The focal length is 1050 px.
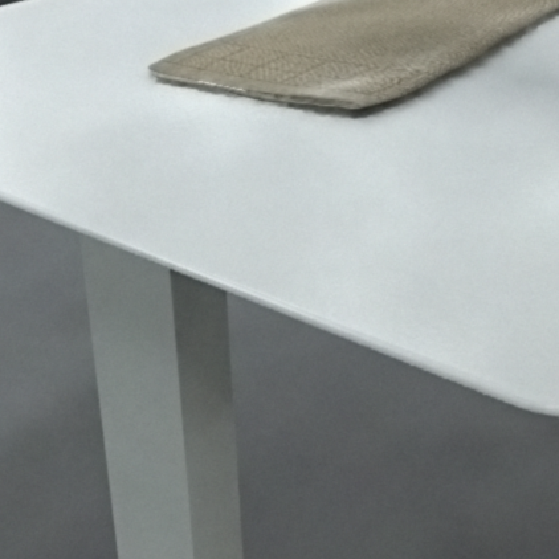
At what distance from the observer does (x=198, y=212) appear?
0.446 meters

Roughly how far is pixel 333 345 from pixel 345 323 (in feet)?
4.865

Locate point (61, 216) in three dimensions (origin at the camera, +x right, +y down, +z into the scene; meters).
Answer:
(-0.093, -0.027, 0.447)

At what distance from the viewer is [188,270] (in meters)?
0.402

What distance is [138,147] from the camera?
51.5cm

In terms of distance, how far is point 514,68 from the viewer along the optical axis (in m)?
0.609

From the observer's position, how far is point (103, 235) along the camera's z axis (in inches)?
16.96

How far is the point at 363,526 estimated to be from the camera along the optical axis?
4.727 ft

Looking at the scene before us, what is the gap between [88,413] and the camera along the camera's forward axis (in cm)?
169.8

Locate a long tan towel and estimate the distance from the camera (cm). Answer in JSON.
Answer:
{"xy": [334, 64], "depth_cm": 61.1}

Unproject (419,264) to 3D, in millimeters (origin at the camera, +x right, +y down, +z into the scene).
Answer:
(53, -6, 398)

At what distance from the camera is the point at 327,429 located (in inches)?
64.17

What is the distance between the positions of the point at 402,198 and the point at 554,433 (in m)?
1.225

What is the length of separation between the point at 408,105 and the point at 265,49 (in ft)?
0.416

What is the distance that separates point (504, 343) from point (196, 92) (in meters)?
0.299
